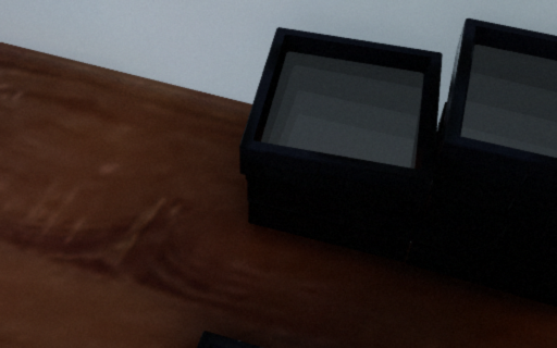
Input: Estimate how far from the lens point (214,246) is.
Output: The depth is 37.9 centimetres.
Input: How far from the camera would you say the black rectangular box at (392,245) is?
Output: Depth: 36.6 centimetres.
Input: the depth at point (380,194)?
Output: Around 32.2 centimetres.
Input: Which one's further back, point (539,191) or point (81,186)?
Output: The more distant is point (81,186).
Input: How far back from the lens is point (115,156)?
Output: I'd say 41.7 centimetres.
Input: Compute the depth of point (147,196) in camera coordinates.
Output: It's roughly 39.9 centimetres from the lens.
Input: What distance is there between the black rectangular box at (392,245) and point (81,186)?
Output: Close to 18.2 centimetres.
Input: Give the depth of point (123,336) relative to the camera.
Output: 34.3 centimetres from the camera.
